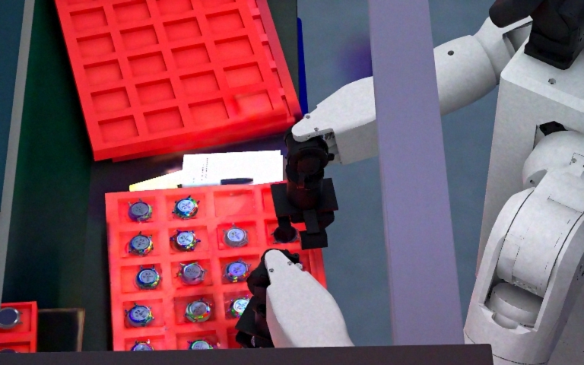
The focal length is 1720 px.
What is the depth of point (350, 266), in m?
4.035
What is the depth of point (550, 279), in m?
2.074
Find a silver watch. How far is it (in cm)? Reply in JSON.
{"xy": [200, 274], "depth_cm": 293.0}
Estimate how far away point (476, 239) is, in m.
4.088
